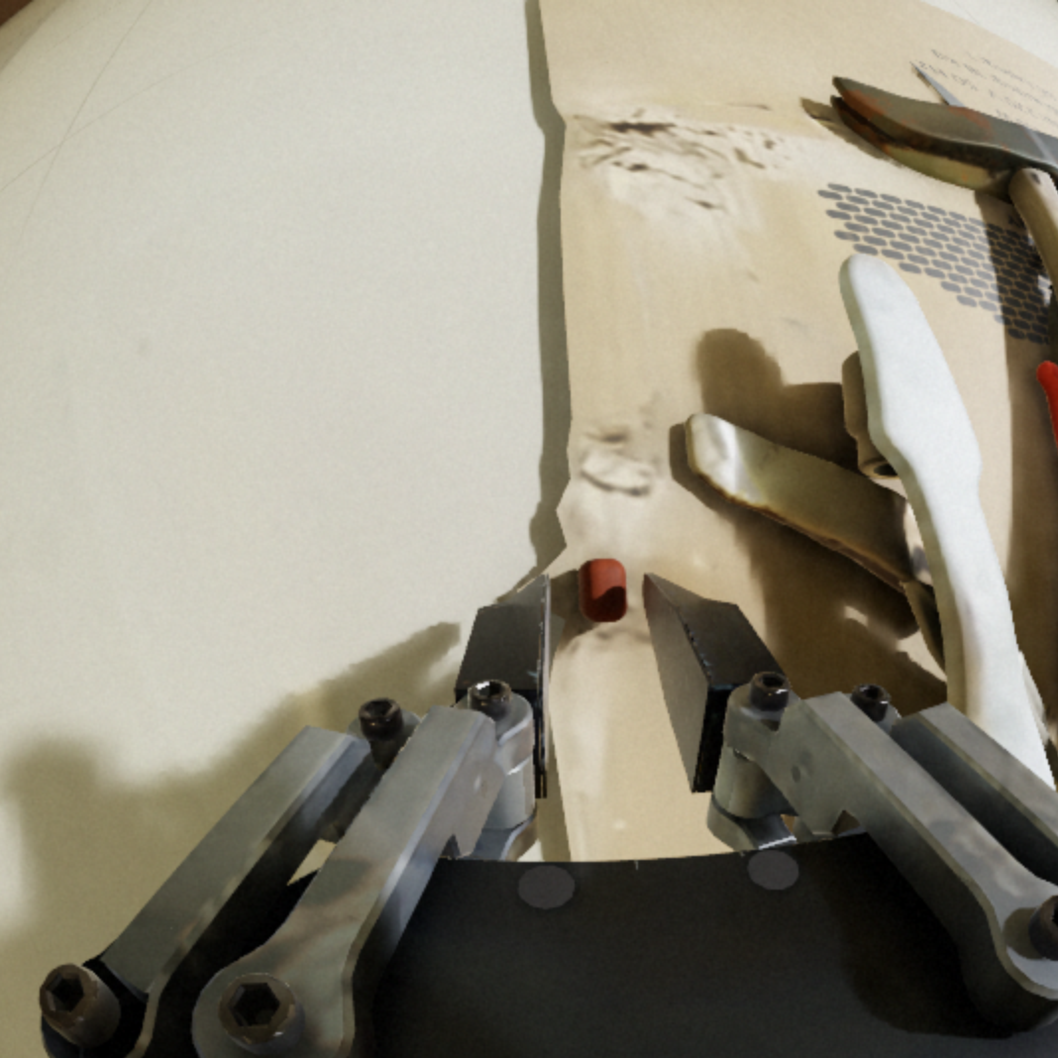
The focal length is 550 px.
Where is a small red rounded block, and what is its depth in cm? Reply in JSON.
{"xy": [597, 581], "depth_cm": 13.3}
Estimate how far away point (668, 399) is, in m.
0.154
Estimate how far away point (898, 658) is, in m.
0.145
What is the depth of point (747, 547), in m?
0.149
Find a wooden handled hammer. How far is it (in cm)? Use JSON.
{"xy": [1033, 183], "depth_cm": 14.6}
